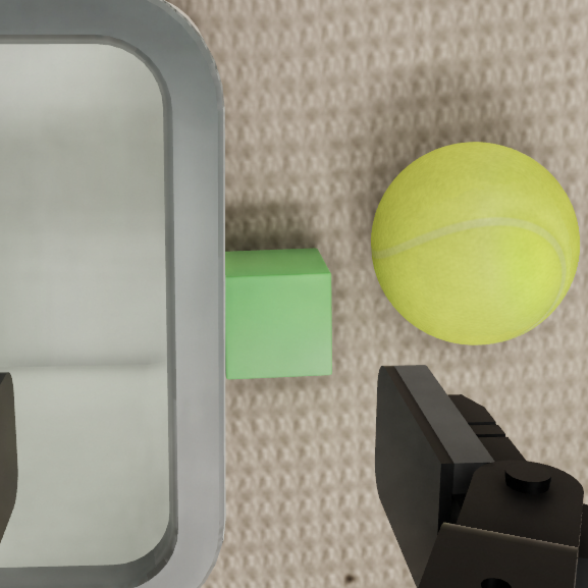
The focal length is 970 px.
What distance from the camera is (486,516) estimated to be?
0.345ft

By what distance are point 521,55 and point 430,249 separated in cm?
9.3

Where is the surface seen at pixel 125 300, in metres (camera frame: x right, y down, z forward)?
(-0.061, 0.002, 0.350)

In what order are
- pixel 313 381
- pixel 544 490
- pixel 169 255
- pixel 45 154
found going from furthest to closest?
pixel 313 381 > pixel 45 154 > pixel 169 255 > pixel 544 490

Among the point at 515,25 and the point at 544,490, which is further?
the point at 515,25

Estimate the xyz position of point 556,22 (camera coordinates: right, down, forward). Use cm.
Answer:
(9.2, -9.5, 34.3)

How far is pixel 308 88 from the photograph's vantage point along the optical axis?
1.116 feet

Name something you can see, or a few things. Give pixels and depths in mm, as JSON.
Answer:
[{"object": "yellow tennis ball", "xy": [436, 250], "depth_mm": 298}]

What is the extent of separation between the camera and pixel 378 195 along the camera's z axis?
35.4 cm

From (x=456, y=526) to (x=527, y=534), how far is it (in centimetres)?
1.2

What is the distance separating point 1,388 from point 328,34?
22.8 cm

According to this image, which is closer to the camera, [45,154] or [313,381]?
[45,154]

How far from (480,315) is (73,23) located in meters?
0.171

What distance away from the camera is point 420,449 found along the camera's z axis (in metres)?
0.129

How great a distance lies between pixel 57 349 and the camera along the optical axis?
1.157ft

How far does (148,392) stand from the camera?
1.089 feet

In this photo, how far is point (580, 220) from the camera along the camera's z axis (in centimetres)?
36.4

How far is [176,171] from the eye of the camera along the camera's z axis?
0.603ft
